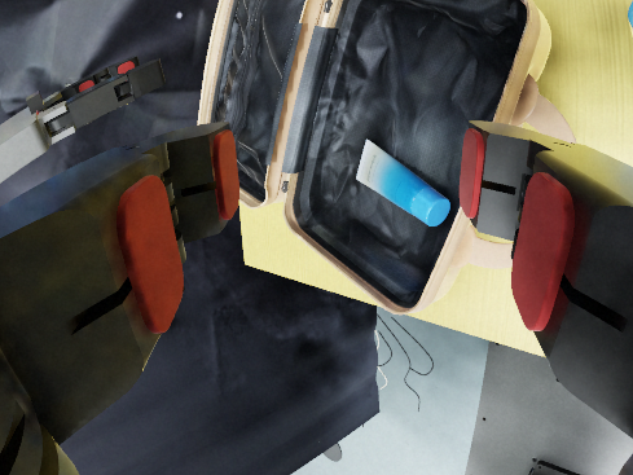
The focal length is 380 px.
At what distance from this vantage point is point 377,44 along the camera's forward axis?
1.255ft

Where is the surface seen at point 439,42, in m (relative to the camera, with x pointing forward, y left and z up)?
(0.328, -0.113, 0.196)

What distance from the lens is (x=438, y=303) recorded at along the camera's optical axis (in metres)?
0.39

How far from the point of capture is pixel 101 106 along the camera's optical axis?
1.450 feet

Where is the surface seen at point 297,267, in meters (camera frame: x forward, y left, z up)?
(0.573, 0.029, -0.045)

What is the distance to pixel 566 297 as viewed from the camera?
61mm

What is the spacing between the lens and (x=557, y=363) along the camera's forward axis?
0.06m

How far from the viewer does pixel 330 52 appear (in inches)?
15.15

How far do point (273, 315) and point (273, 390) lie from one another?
9.87 inches

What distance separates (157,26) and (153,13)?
0.111ft

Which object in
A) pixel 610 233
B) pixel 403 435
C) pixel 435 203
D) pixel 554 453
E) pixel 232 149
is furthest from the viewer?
pixel 403 435

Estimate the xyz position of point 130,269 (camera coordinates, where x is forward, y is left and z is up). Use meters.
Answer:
(0.071, 0.038, -0.005)

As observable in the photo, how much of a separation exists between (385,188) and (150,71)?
36.6 cm

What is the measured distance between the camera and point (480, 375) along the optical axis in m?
1.15

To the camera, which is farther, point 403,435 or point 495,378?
point 403,435

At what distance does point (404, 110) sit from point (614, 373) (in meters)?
0.36

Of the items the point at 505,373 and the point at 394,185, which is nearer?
the point at 394,185

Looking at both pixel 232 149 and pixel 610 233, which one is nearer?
pixel 610 233

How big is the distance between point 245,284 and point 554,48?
37.50 inches

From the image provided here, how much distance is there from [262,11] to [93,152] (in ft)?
1.67

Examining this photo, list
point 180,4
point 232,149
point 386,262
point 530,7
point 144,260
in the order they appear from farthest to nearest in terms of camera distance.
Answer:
point 180,4, point 386,262, point 530,7, point 232,149, point 144,260

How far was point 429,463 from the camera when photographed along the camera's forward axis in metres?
1.39

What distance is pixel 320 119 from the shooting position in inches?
16.71
